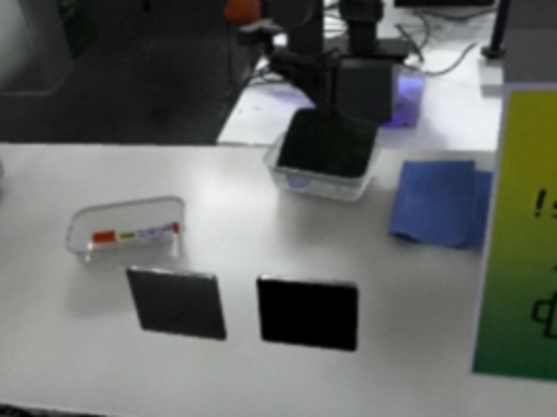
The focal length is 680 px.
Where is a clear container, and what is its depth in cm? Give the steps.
Position in the image: (100, 221)
Opposite edges: (65, 243), (186, 227)
Span in the image = sqrt((186 - 65)**2 + (243 - 227)**2) = 122 px
Real span ~ 18.4 cm
Distance from the camera = focal length * real span / span in the image = 680 * 18.4 / 122 = 102.6 cm
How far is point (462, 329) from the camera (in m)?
0.83
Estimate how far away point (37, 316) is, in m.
0.95
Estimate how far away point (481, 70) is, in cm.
162.4
